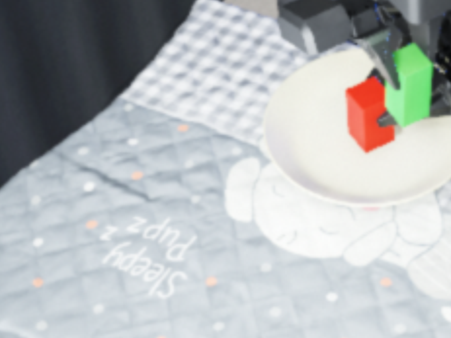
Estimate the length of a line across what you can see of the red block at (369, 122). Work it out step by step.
Actual span ≈ 6.5 cm
Endpoints: (361, 82), (375, 148)
Span in pixels = sqrt((375 - 361)^2 + (148 - 82)^2) = 67 px
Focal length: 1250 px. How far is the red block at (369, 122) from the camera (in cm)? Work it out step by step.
Distance from the camera = focal length * actual span / span in pixels = 1250 * 6.5 / 67 = 121.3 cm
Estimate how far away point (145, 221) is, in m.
1.126
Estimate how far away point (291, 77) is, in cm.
121.7
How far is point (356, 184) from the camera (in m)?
1.138
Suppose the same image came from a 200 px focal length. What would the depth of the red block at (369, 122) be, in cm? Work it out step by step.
Distance from the camera = focal length * actual span / span in pixels = 200 * 6.5 / 67 = 19.4 cm
